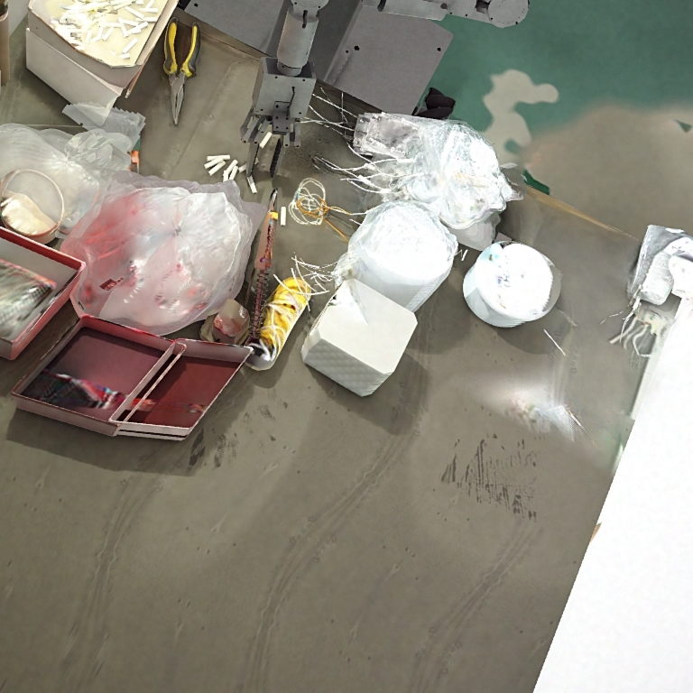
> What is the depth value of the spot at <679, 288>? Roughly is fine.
~2.0 meters
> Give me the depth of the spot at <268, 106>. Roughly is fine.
~1.8 meters
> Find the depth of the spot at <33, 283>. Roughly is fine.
~1.7 meters
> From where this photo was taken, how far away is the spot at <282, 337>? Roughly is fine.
~1.8 meters
